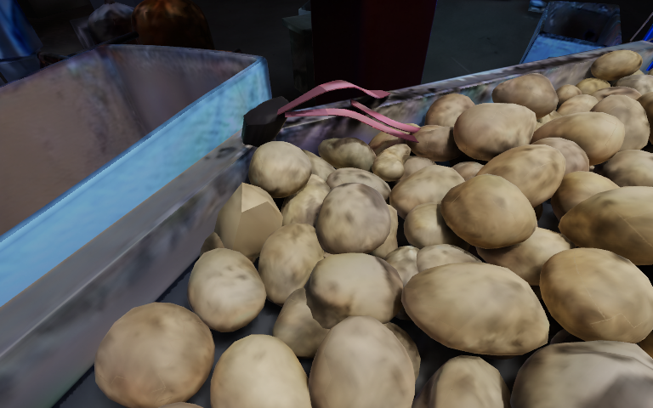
- Range to the yellowish brown potato located at (x=486, y=200)?
- From the lens, the yellowish brown potato located at (x=486, y=200) is about 16.1 cm away.
- dist the surface at (x=326, y=193) to the surface at (x=576, y=346)?
- The Euclidean distance from the surface at (x=326, y=193) to the surface at (x=576, y=346) measures 15.5 cm.
- How far does the camera sit from the loose potato located at (x=587, y=288)?
- The loose potato located at (x=587, y=288) appears at a camera distance of 12.9 cm.
- What's nearer the camera in this picture, the pink ribbon located at (x=380, y=94) or the surface at (x=557, y=271)?
- Looking at the pink ribbon located at (x=380, y=94) and the surface at (x=557, y=271), the camera sits closer to the surface at (x=557, y=271).
- Now determine: the surface at (x=229, y=258) or the surface at (x=184, y=155), which is farther from the camera?
- Given the surface at (x=229, y=258) and the surface at (x=184, y=155), the farther one from the lens is the surface at (x=184, y=155).
- What's the distance from my viewpoint to the surface at (x=576, y=346)?
- The distance between the lens and the surface at (x=576, y=346) is 12.6 cm.
- Which of these is closer to the viewer: the surface at (x=482, y=300) or the surface at (x=427, y=116)?
- Of the surface at (x=482, y=300) and the surface at (x=427, y=116), nearest the camera position is the surface at (x=482, y=300).
